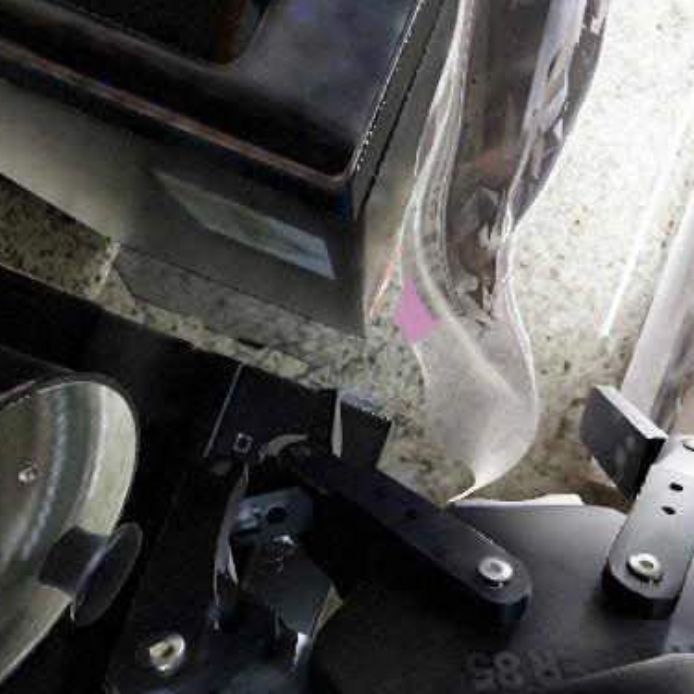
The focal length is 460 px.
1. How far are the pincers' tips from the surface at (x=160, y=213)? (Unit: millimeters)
Around 193 millimeters to the surface at (x=160, y=213).
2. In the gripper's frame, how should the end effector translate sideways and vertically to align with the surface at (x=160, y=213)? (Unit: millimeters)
Move the gripper 143 millimeters left and 55 millimeters up.
